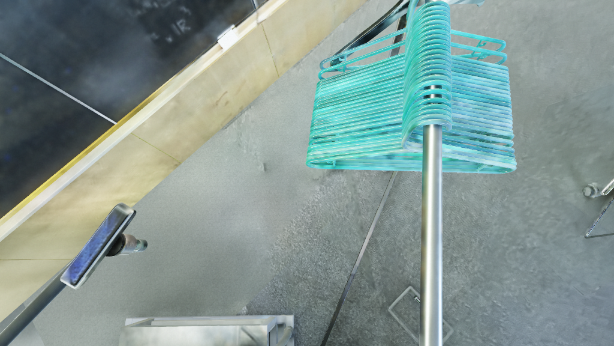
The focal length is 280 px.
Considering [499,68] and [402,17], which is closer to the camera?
[499,68]

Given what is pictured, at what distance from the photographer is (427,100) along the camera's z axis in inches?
15.94

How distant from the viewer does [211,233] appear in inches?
79.78

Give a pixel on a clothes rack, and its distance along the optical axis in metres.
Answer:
(432,314), 0.333 metres

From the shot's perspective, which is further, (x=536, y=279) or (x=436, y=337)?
(x=536, y=279)

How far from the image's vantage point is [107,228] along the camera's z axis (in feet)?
1.785

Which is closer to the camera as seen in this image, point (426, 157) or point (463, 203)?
point (426, 157)

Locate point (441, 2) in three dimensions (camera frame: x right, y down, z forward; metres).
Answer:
(0.214, -0.272, 0.449)

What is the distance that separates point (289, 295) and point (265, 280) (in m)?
0.191

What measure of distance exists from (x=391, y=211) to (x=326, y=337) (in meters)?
0.885

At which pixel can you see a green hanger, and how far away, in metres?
[383, 95], 0.560 metres

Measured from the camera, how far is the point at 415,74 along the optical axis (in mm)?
435

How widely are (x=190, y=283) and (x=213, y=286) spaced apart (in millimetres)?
167

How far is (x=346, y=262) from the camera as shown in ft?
6.140

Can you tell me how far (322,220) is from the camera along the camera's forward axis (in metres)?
1.967

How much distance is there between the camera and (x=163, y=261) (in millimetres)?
2007

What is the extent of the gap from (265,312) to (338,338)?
48.8 centimetres

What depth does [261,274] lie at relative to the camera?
191.0 centimetres

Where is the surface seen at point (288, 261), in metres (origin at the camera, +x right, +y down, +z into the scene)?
(-0.129, 0.598, 1.915)
